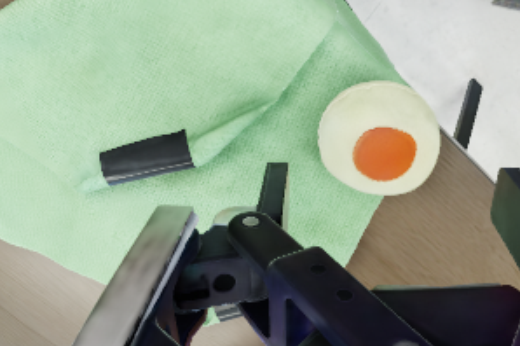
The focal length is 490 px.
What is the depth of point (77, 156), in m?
0.240
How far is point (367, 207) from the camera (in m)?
0.253
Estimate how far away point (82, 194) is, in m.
0.251
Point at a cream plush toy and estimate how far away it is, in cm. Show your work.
Position in the image: (369, 117)
Endpoints: (319, 138), (439, 138)
Size in the image = 439 - 319 = 120 px
True size ~ 5.3 cm
Depth = focal length * true size / size in the image = 490 * 5.3 / 120 = 21.6 cm
